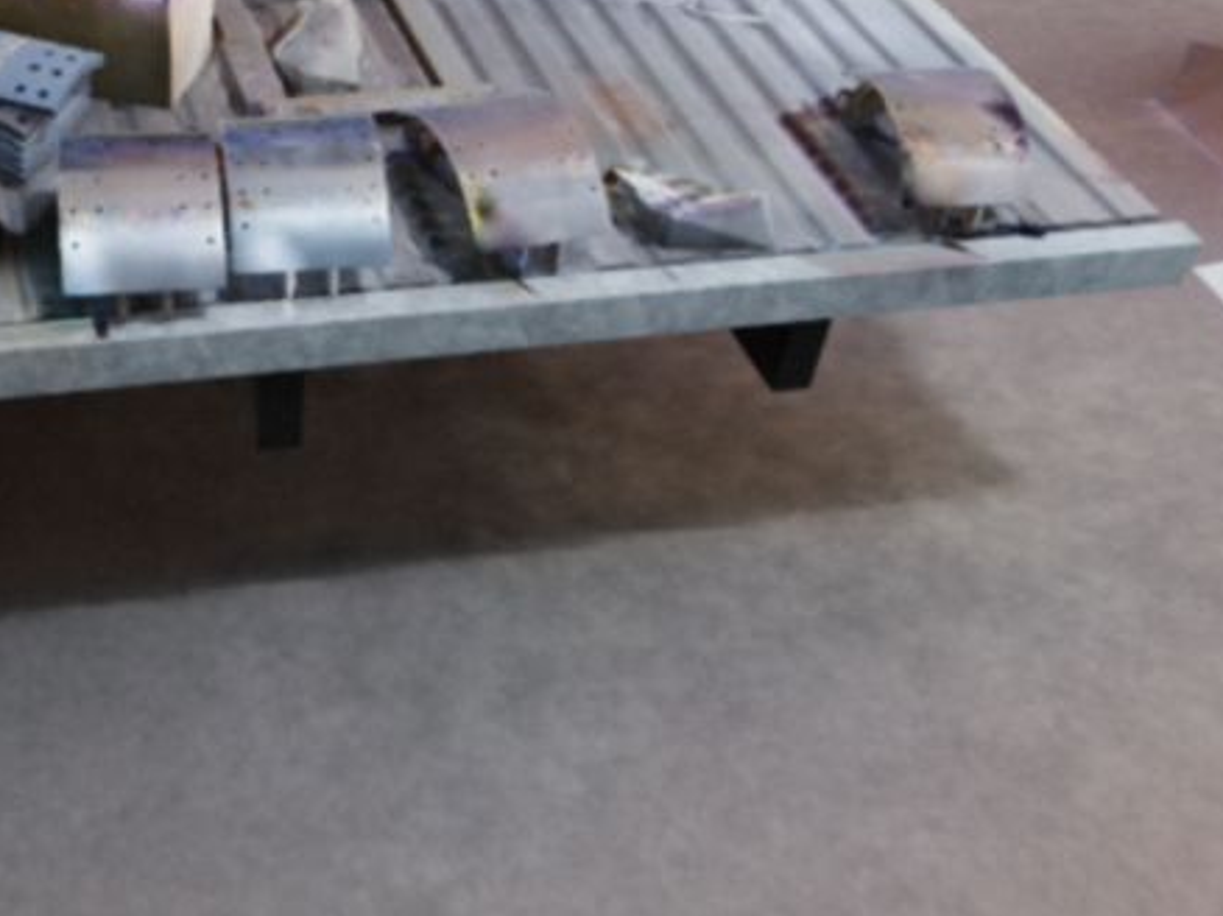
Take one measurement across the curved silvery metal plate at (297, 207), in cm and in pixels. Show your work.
Physical size ≈ 18.4 cm
Opposite edges: (229, 213), (387, 200)
Size in pixels = √((387 - 229)² + (213 - 200)²) = 159 px
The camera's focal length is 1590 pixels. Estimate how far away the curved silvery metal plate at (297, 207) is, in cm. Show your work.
Depth = focal length · physical size / size in pixels = 1590 · 18.4 / 159 = 184.0 cm
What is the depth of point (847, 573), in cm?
254.0
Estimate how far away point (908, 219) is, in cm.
211.7
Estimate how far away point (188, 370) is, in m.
1.863
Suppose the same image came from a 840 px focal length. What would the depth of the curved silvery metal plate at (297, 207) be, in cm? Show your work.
Depth = focal length · physical size / size in pixels = 840 · 18.4 / 159 = 97.2 cm
